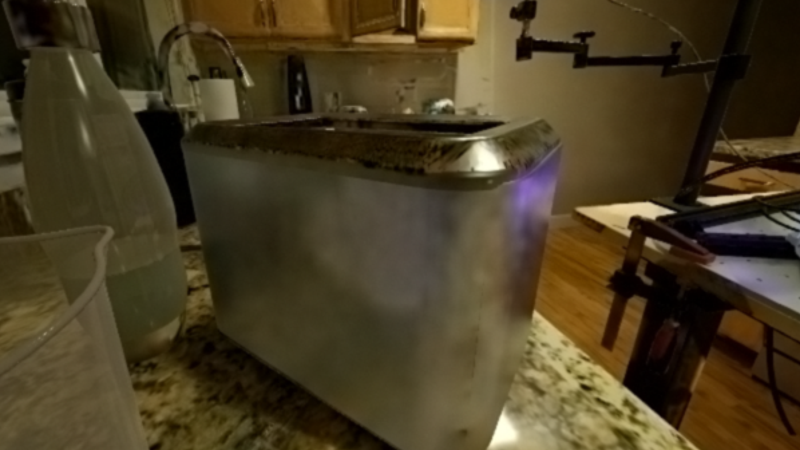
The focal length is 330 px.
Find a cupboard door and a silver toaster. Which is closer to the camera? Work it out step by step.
Cupboard door: at (444, 12), depth ≈ 176.1 cm
Silver toaster: at (410, 217), depth ≈ 14.8 cm
Comparison: 14.8 < 176.1
Closer to the camera: silver toaster
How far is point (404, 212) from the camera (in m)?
0.15
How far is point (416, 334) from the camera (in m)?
0.17
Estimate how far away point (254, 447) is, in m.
0.22
